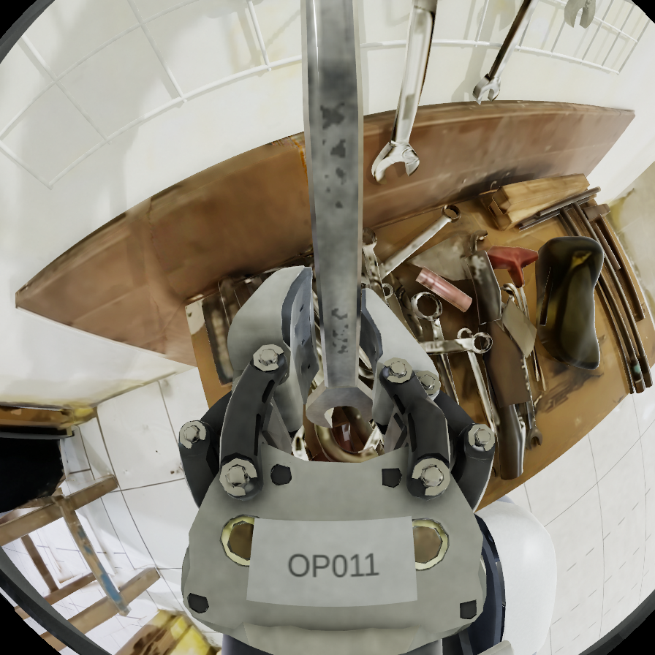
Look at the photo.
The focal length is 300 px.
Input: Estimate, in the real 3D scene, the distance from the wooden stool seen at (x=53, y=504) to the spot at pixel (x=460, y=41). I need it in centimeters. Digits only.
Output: 112.3
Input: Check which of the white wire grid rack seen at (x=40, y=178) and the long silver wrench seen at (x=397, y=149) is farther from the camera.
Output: long silver wrench
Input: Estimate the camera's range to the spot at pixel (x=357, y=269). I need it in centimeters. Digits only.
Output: 11.2
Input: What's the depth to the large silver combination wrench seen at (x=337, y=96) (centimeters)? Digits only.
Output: 6.8
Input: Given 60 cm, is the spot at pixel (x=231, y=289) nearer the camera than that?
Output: Yes
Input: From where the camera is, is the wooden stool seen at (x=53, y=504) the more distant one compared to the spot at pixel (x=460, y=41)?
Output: Yes
